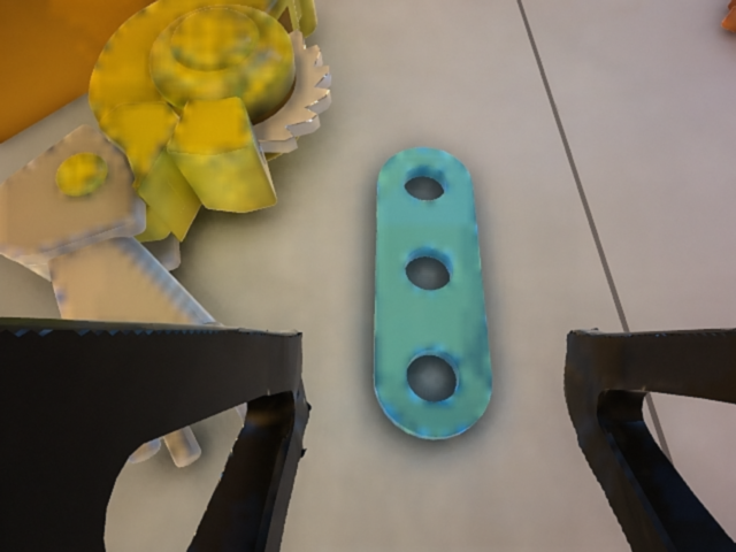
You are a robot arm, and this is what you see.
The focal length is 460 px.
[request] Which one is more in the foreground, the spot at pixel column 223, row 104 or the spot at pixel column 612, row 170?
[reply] The spot at pixel column 223, row 104
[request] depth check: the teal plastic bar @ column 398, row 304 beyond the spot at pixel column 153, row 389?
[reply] Yes
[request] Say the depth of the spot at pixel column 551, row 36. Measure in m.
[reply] 0.216 m
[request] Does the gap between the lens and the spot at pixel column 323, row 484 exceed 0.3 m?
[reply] No
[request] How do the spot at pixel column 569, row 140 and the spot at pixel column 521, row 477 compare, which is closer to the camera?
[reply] The spot at pixel column 521, row 477
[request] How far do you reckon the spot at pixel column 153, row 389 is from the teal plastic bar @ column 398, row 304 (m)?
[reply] 0.116 m
